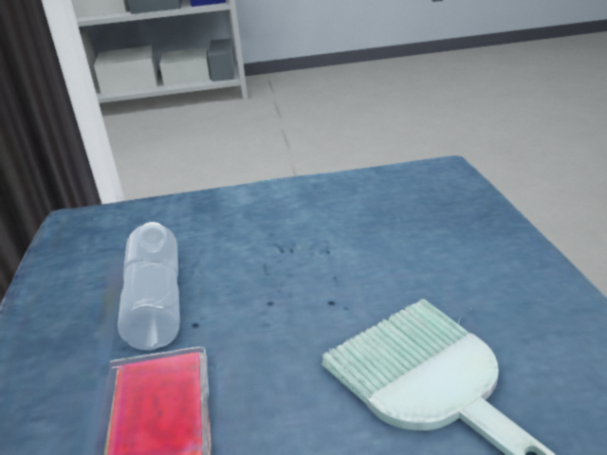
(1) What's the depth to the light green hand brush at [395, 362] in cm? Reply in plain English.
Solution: Seen from the camera, the light green hand brush at [395, 362] lies at a depth of 49.9 centimeters.
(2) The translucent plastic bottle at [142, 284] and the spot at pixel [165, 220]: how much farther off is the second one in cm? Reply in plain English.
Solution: The spot at pixel [165, 220] sits deeper in the scene than the translucent plastic bottle at [142, 284], by 21.6 centimeters.
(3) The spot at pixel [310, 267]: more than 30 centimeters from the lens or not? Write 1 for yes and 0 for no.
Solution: 1
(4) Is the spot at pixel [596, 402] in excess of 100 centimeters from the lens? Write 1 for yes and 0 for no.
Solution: 0
